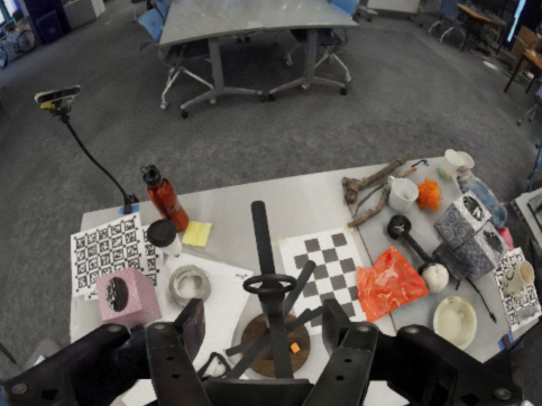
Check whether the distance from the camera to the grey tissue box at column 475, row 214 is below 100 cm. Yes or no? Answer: yes
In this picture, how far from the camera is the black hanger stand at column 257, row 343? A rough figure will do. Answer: 26 cm
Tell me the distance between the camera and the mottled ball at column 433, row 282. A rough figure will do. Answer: 61 cm
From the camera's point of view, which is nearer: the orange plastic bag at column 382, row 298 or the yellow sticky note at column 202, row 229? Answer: the orange plastic bag
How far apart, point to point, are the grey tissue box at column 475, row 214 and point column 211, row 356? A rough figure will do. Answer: 82 cm
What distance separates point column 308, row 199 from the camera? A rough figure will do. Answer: 84 cm
